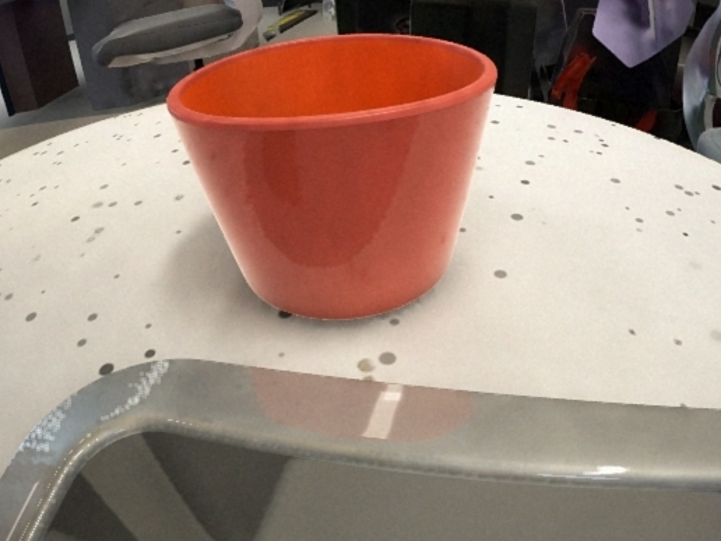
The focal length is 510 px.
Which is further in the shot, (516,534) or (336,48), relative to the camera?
(336,48)

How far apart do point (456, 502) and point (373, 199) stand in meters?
0.046

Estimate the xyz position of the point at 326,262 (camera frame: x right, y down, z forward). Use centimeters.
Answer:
(-0.5, -0.1, 8.2)

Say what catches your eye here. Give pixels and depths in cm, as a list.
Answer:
- chair [129,46]: 123.0 cm
- orange cup [274,150]: 6.7 cm

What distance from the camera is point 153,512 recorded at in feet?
0.275

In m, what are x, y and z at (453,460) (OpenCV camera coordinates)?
(0.013, 0.026, 0.066)

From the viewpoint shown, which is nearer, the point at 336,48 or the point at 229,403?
the point at 229,403

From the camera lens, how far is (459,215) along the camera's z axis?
0.091 metres

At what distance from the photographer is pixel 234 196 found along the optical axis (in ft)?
0.252

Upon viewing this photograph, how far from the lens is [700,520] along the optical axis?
0.062 metres

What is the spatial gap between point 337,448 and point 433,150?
0.045 meters

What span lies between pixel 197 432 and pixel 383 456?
2.9cm

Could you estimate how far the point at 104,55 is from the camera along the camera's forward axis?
123.8cm

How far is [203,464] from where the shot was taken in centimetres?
7.8

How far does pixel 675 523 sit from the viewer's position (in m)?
0.063

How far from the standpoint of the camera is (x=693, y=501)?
6.0cm

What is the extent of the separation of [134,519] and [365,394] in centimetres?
5.0

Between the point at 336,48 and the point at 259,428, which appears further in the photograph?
the point at 336,48
